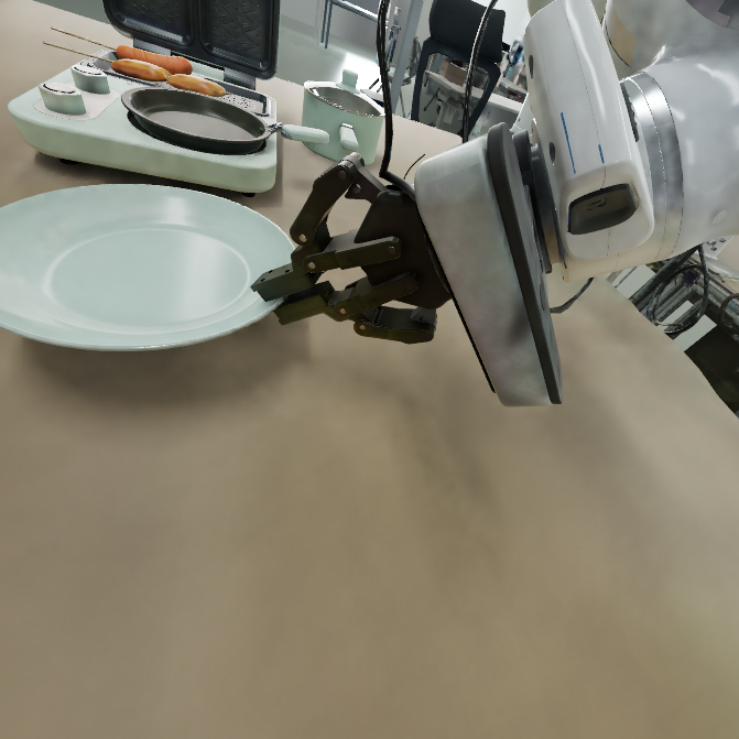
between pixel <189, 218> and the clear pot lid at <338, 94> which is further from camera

The clear pot lid at <338, 94> lies farther out.

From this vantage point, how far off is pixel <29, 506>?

Roughly 0.22 meters.

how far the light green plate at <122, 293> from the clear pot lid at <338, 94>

0.55 meters or so.

